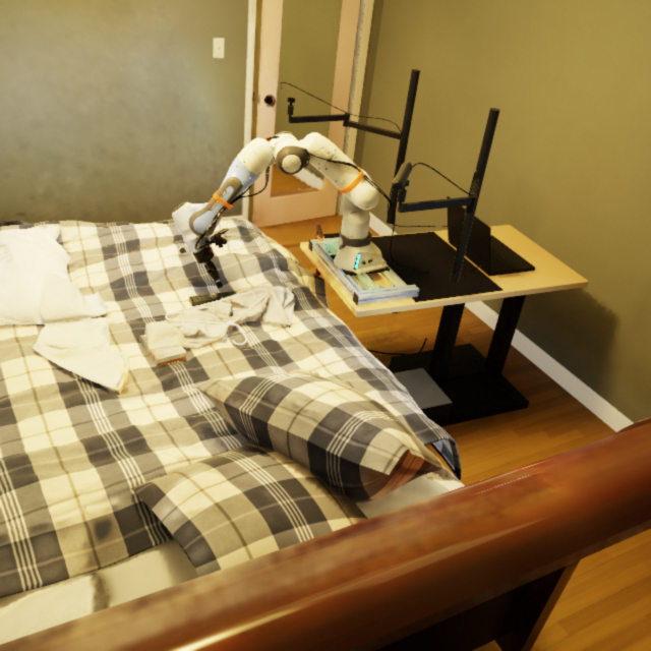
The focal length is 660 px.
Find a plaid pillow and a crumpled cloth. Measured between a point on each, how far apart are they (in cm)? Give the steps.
Plaid pillow: at (356, 439), depth ≈ 164.4 cm
Crumpled cloth: at (155, 337), depth ≈ 235.6 cm
Offset in the image plane ≈ 72.6 cm
Depth offset = 235.6 - 164.4 = 71.2 cm
Straight-line distance = √(offset in the image plane² + depth offset²) = √(72.6² + 71.2²) = 101.7 cm
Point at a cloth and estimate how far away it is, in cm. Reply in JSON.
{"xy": [79, 344], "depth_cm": 228.3}
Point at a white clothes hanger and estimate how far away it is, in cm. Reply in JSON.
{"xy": [232, 322], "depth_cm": 247.9}
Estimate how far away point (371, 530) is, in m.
1.040
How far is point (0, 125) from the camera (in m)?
3.662
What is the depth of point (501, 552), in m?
0.925
